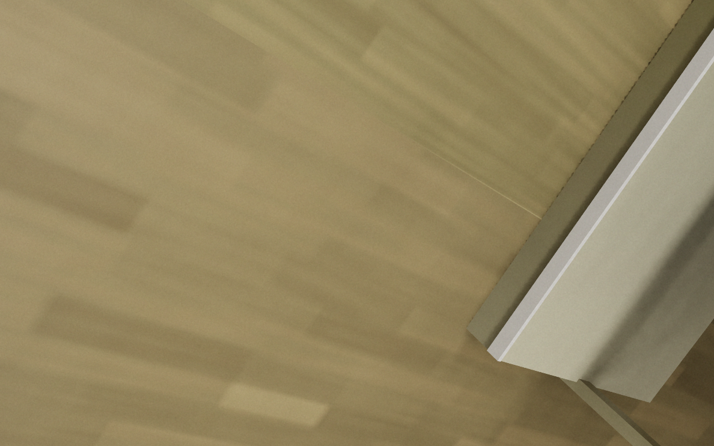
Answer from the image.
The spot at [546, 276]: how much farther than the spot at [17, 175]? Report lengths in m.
about 0.60 m

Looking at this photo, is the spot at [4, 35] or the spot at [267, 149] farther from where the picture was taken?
the spot at [267, 149]

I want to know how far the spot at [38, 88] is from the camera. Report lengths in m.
about 1.18 m

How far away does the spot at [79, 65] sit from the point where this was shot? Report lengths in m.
about 1.19 m

